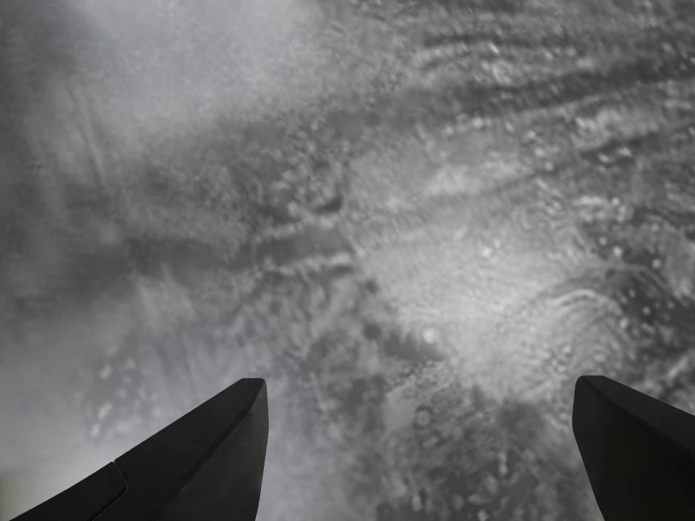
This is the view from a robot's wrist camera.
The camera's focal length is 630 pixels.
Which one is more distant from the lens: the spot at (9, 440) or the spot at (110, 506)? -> the spot at (9, 440)
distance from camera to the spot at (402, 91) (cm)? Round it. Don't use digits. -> twenty-three centimetres
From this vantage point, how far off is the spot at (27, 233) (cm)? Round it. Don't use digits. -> twenty-two centimetres
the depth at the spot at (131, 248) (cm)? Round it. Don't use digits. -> twenty-two centimetres
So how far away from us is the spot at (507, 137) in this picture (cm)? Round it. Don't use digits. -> twenty-three centimetres
